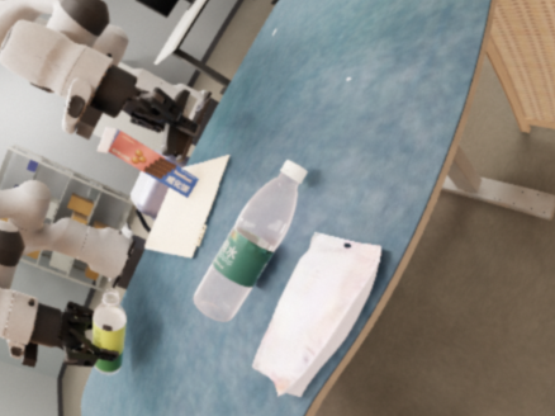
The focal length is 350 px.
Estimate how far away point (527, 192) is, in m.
0.737
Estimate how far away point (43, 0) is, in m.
0.475
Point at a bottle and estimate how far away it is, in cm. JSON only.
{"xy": [113, 326], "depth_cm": 56.0}
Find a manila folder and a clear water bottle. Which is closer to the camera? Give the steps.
Manila folder: at (174, 237), depth ≈ 74.9 cm
Clear water bottle: at (265, 235), depth ≈ 41.3 cm
Compare the depths: 41.3 < 74.9
Answer: clear water bottle
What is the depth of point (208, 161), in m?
0.756
